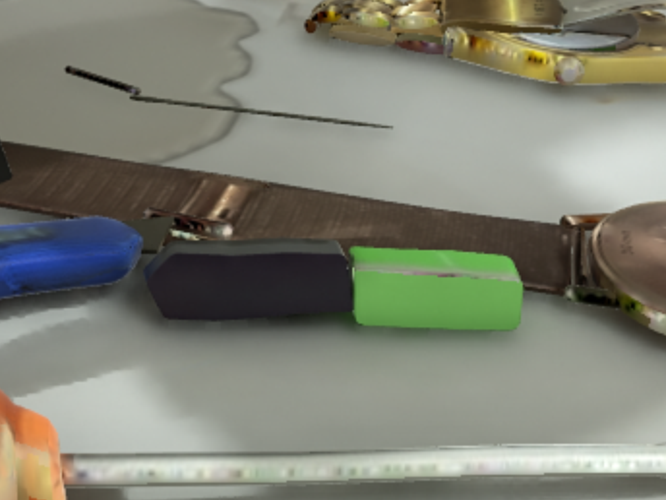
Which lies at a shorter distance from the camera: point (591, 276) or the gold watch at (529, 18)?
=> Point (591, 276)
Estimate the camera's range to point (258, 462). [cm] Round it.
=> Roughly 15 centimetres
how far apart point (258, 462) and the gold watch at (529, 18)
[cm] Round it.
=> Roughly 16 centimetres
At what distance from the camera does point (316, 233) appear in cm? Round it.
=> Roughly 21 centimetres
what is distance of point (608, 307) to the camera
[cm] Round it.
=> Roughly 19 centimetres
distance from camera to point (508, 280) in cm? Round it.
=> Roughly 19 centimetres
